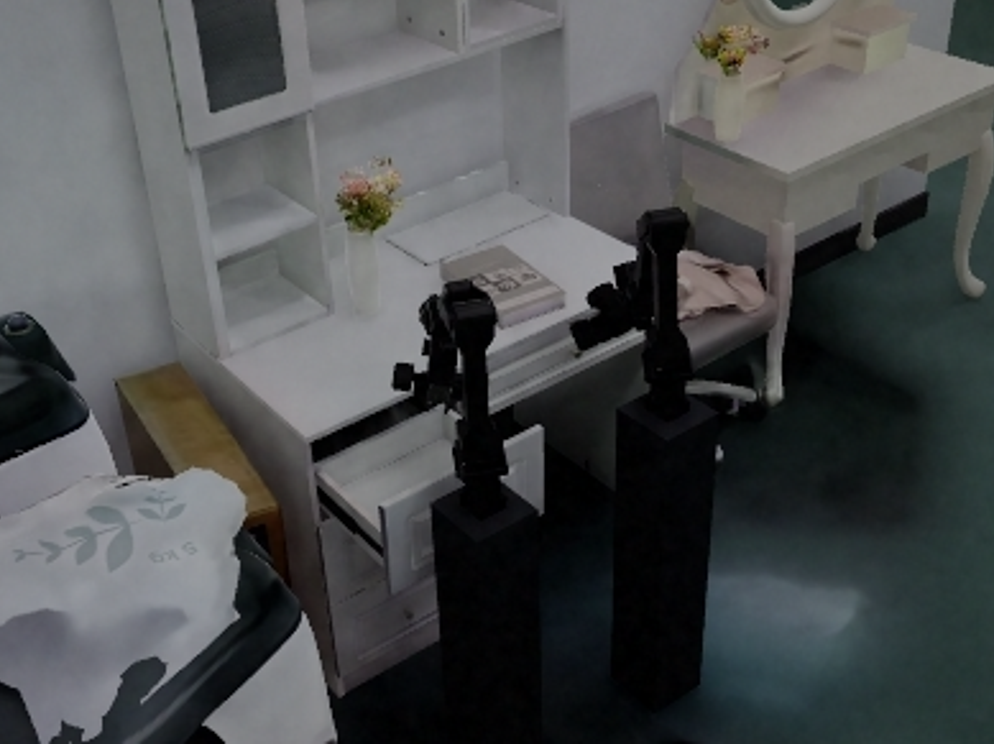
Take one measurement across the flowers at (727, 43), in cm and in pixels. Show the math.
Actual size: about 12.6 cm
Endpoints: (713, 58), (748, 23)
Size in pixels = sqrt((748 - 713)^2 + (58 - 23)^2) = 49 px
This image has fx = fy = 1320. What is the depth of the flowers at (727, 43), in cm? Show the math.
Distance from the camera = focal length * actual size / size in pixels = 1320 * 12.6 / 49 = 339.4 cm
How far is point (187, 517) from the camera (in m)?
1.903
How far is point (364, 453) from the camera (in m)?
2.807
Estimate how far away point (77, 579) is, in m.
1.801
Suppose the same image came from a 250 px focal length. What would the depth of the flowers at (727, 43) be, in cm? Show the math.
Distance from the camera = focal length * actual size / size in pixels = 250 * 12.6 / 49 = 64.3 cm
